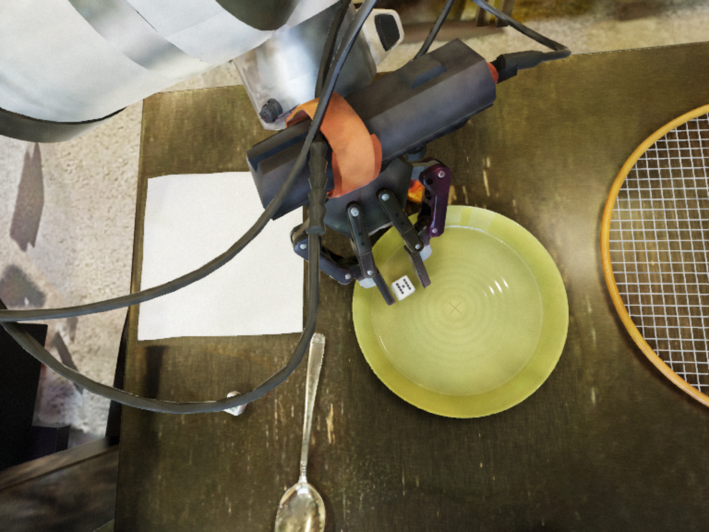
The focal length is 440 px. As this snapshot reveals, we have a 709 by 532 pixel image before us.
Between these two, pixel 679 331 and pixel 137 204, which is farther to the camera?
pixel 137 204

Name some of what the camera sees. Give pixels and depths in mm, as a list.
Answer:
- metal spoon [295, 501]: 387 mm
- orange badminton racket [670, 126]: 404 mm

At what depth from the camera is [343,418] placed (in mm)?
399

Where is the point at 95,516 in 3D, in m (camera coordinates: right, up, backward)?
(-0.344, -0.333, -0.584)

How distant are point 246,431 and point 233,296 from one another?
12.7cm

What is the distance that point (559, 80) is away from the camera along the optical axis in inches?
17.13

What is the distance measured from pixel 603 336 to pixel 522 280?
0.084 m

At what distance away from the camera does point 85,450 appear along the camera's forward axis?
0.601 meters

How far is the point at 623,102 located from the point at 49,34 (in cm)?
46.0

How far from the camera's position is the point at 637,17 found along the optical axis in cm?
86.3

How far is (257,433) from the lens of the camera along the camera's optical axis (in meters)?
0.405

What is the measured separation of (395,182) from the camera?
329 millimetres

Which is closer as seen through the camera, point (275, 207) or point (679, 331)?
point (275, 207)

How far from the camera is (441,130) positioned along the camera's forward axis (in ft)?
0.755

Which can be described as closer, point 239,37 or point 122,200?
point 239,37

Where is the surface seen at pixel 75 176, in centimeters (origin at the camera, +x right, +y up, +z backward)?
(-59.7, 19.0, -94.1)

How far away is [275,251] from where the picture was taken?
0.433 metres

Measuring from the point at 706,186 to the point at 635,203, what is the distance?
59 mm
